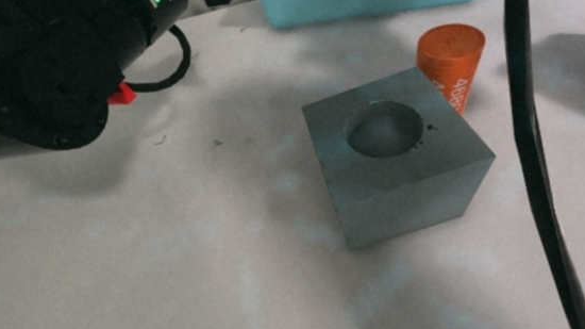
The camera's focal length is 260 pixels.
Looking through the camera, point <445, 84> is about 20 cm away.
Looking through the camera, point <184, 245> is about 26 cm away.
Looking through the camera, point <23, 72> is about 13 cm away.
Looking through the camera, point <454, 48> is about 19 cm away.
Looking through the camera, point <444, 315> is about 16 cm away.
